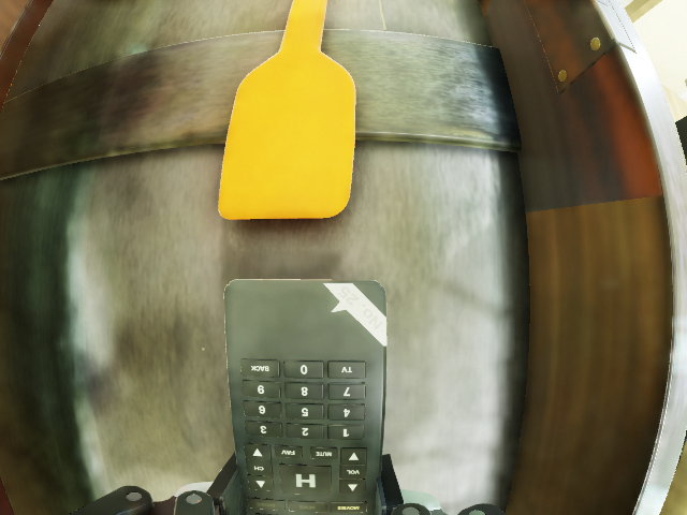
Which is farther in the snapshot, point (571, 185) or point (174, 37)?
point (174, 37)

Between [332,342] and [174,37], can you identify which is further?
[174,37]

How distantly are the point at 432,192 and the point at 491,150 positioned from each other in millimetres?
43

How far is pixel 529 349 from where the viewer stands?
143 mm

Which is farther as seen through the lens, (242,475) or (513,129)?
(513,129)

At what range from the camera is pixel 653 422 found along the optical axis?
60mm

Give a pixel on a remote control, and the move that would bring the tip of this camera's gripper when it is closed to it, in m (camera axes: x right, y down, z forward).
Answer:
(290, 361), offset (-0.004, -0.058, -0.020)

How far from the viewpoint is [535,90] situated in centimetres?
12.8

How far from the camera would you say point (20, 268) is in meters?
0.137

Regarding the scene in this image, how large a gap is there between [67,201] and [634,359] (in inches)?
10.81

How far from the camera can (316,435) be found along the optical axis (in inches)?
3.87

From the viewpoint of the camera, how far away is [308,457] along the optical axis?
99 mm

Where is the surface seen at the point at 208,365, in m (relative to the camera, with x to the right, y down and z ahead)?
(-0.062, 0.050, 0.138)

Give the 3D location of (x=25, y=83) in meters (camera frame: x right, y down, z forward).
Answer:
(-0.260, -0.143, 0.150)

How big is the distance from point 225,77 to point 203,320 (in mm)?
123

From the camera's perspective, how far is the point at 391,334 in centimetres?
14.3

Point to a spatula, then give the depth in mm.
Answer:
(278, 166), 126 mm

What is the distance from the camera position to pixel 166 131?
0.142m

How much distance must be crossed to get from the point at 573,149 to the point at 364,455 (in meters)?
0.142
